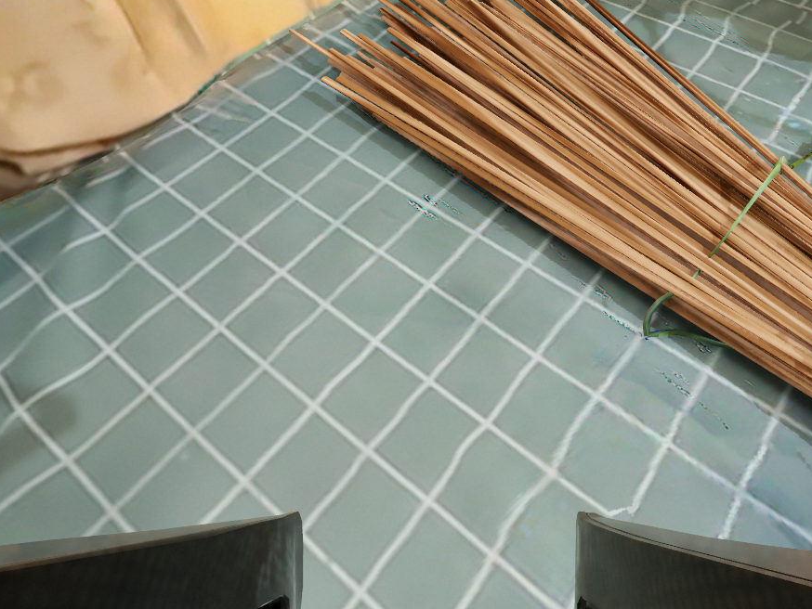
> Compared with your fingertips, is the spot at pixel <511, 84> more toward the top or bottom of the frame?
The spot at pixel <511, 84> is nearer the top of the frame than the fingertips.
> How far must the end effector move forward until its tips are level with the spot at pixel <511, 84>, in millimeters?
About 303 millimeters along the axis.
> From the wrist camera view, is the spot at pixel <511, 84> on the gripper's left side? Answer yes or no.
No
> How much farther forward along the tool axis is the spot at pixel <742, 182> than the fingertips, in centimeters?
Roughly 24 centimeters.
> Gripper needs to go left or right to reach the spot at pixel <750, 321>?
Going by the photo, right.
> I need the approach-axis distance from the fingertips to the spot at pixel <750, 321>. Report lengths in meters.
0.19 meters in the pointing direction.
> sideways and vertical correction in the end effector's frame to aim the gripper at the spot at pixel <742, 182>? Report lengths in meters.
Move the gripper 0.18 meters to the right and 0.10 meters up.
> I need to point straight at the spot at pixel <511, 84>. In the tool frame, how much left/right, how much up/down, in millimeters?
To line the gripper up with the spot at pixel <511, 84> in its own frame, it should move 38 millimeters to the right and 189 millimeters up.
